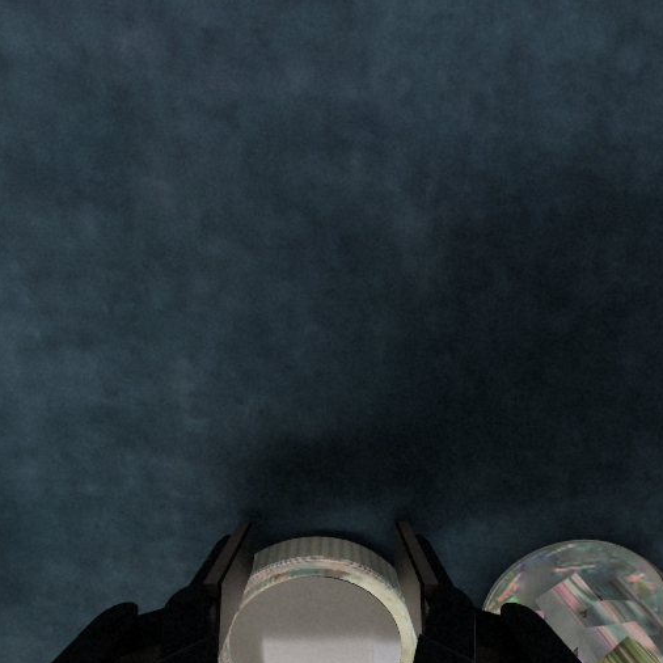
Along the viewing direction, how far away is the spot at x=333, y=220?
0.106 meters

Work out whether the spot at x=410, y=650 or the spot at x=485, y=50 is the more distant one.
the spot at x=410, y=650

What's the depth to the spot at x=518, y=72?
0.098 meters

Compute the depth of the spot at x=376, y=195 in camera coordinates.
0.105 meters

What's the distance to the spot at x=653, y=227 from the camera position?
0.106 meters

Measure how far the spot at x=485, y=50 and the spot at x=282, y=300 are from each other.
0.127 meters

